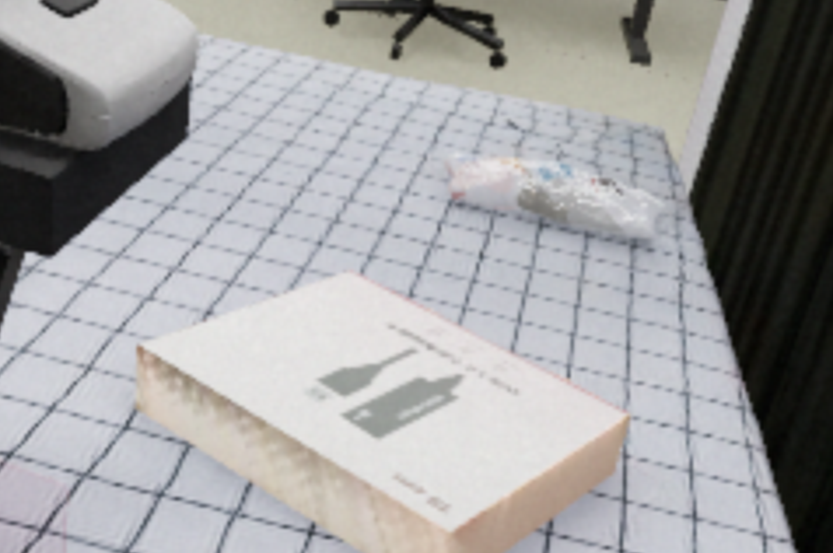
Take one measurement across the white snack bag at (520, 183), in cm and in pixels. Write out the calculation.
True size ~ 18.5 cm
Endpoints: (444, 166), (657, 215)
Apparent size = sqrt((657 - 444)**2 + (215 - 166)**2) = 219 px
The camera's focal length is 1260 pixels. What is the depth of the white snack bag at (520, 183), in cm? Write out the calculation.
Depth = focal length * true size / apparent size = 1260 * 18.5 / 219 = 106.4 cm
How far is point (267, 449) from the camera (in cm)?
61.7
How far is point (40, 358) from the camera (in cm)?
69.9
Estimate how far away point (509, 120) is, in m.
1.269
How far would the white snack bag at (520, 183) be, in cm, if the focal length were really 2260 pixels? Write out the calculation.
Depth = focal length * true size / apparent size = 2260 * 18.5 / 219 = 190.9 cm
